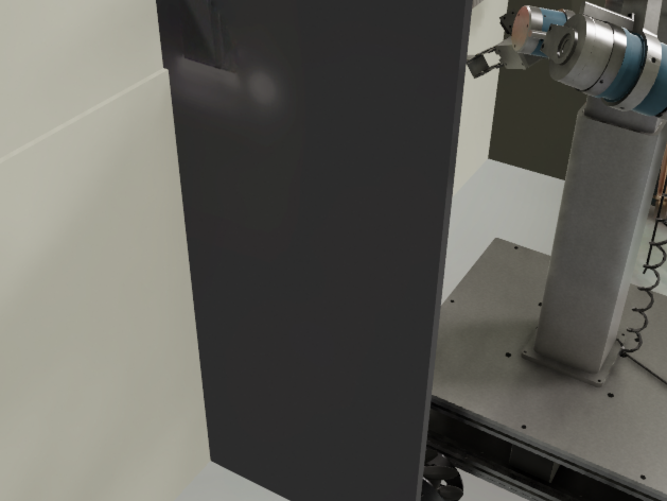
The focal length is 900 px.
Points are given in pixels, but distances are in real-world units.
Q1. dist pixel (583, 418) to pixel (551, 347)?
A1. 0.16 metres

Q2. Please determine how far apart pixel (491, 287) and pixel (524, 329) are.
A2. 0.15 metres

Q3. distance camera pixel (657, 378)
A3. 1.79 metres

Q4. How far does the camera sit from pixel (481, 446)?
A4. 1.87 metres

